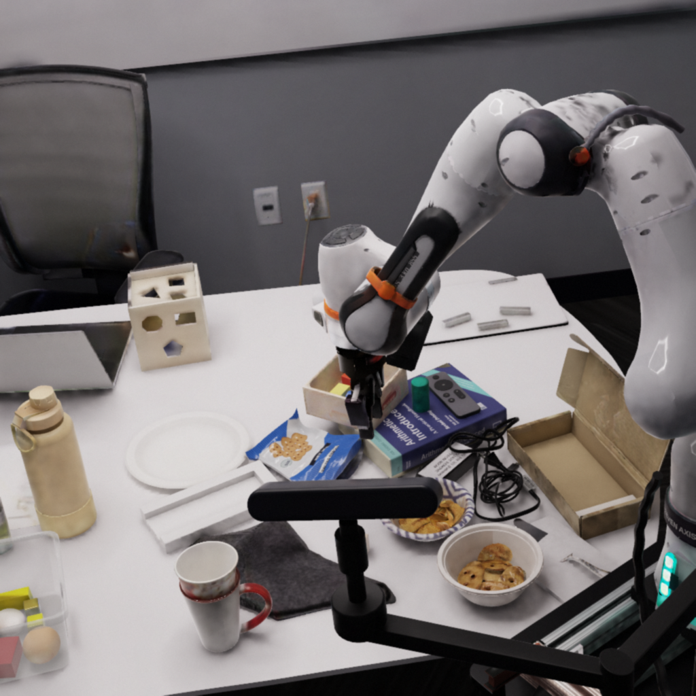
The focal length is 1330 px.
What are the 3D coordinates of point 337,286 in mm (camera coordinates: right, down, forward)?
(-15, -89, 1913)

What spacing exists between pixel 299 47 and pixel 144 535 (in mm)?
1783

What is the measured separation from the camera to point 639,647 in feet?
4.032

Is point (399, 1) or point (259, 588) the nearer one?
point (259, 588)

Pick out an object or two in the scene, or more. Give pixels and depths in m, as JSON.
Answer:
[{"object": "off-white bowl", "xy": [481, 535], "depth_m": 2.003}, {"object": "green cylinder", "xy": [417, 384], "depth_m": 2.266}, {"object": "white plate", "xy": [175, 450], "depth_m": 2.339}, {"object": "dark grey remote", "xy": [455, 396], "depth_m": 2.307}, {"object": "white rectangular container", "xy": [227, 496], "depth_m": 2.201}]

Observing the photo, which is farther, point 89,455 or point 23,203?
point 23,203

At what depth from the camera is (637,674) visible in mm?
1222

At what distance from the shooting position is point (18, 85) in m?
3.318

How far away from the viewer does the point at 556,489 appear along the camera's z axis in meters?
2.085

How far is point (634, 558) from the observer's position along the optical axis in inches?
61.26

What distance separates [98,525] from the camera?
2.186m

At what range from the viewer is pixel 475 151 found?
1663 millimetres

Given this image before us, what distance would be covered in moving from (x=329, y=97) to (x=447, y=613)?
2.046m

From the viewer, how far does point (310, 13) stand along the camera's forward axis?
11.452ft

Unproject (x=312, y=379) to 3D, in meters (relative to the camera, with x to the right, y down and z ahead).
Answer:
(-0.061, 0.055, 2.305)

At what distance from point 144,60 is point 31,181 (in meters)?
0.449

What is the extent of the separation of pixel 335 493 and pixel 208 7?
2.517 m

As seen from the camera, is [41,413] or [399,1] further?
[399,1]
